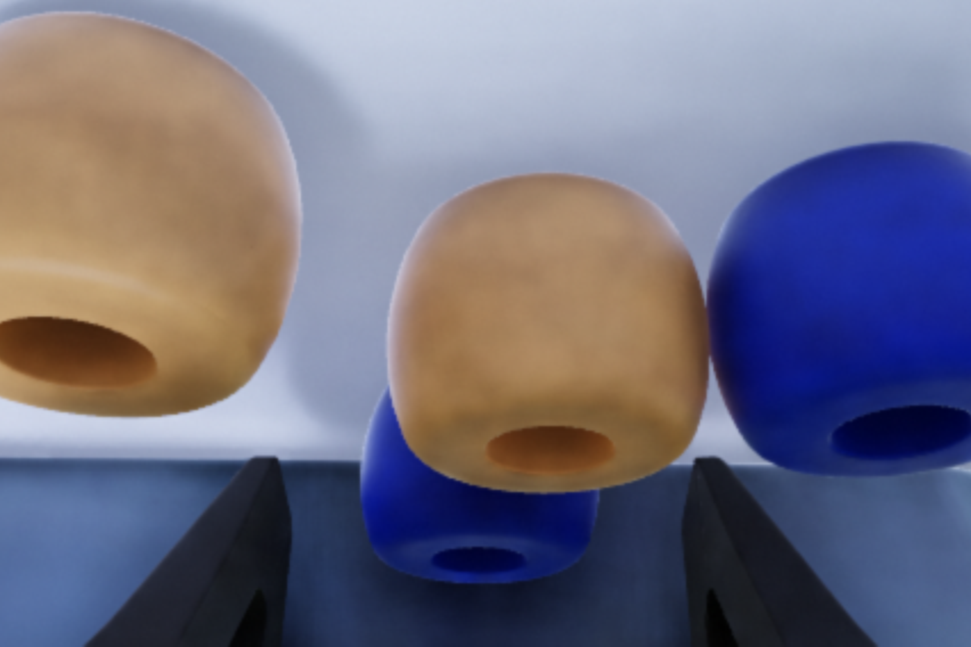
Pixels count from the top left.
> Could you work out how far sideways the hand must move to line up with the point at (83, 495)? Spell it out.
Left fifty-six millimetres
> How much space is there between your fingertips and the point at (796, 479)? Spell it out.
Forty-eight millimetres
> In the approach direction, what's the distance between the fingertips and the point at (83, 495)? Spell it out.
Ten millimetres
